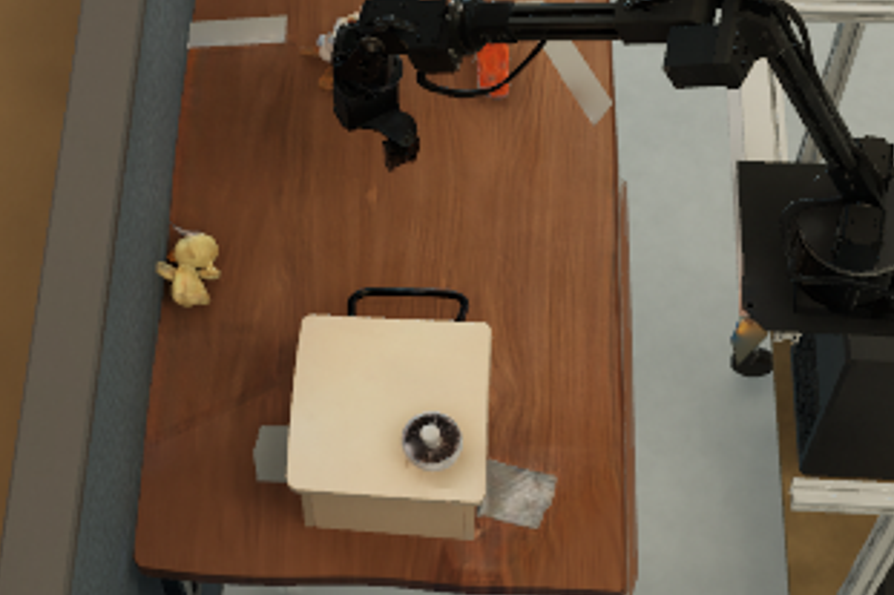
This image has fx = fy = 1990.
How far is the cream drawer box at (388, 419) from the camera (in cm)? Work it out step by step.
True span ≈ 17.0 cm
Edge pixels: (383, 531), (394, 319)
Apparent span = √((394 - 383)² + (531 - 319)²) = 212 px
Distance = focal length × true span / apparent span = 1990 × 17.0 / 212 = 159.6 cm
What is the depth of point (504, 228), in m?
1.750
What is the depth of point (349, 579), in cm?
159.9
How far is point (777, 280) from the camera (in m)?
1.667
